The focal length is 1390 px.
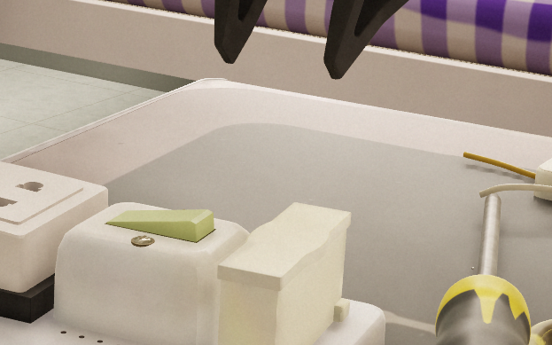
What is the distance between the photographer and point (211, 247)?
1.433 feet

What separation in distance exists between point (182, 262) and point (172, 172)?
0.763ft

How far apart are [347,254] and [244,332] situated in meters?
0.163

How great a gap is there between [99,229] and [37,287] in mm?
29

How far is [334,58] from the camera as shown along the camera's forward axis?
0.467 metres

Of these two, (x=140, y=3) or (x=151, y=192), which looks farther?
(x=140, y=3)

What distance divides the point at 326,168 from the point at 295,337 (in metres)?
0.258

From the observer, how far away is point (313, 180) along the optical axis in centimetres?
65.9

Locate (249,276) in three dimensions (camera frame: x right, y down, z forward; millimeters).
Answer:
(-8, 30, 403)

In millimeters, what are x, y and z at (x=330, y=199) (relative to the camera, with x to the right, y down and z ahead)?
(25, 12, 634)

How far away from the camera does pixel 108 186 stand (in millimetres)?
633

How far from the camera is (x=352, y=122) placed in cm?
76.0

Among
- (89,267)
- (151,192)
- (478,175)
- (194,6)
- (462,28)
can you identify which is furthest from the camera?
(194,6)

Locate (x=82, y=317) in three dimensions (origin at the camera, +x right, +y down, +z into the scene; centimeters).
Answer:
(-6.2, 4.7, 44.4)

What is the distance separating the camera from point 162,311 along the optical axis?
432 millimetres

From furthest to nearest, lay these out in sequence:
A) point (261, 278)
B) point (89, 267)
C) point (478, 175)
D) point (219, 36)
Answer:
point (478, 175) > point (219, 36) > point (89, 267) > point (261, 278)

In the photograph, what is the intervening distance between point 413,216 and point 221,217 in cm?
8.6

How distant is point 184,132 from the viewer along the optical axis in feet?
2.374

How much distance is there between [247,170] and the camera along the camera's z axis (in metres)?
0.668

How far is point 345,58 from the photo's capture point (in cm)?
47.6

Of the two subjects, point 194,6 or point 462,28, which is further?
point 194,6

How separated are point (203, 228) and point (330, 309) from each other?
2.02 inches

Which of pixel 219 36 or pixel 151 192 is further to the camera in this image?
pixel 151 192
